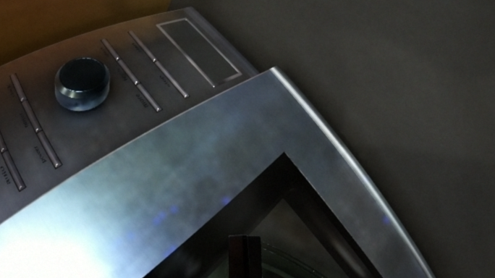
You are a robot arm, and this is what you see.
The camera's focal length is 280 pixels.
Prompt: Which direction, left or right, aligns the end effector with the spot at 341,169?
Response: right

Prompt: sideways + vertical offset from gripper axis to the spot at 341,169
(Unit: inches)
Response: right 2.6 in, down 0.5 in

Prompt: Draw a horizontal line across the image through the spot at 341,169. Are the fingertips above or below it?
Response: below

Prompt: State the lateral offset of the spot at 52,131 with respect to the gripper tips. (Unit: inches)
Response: left 3.6 in

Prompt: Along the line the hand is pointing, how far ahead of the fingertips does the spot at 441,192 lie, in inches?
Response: 2.2 in

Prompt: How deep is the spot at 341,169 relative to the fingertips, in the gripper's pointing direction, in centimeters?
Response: 7.2 cm

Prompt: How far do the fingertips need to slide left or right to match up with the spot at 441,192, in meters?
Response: right 0.149 m

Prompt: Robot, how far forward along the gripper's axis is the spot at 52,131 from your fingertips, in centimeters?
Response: 3.3 cm

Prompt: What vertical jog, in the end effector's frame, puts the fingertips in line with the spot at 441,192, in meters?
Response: down 0.025 m

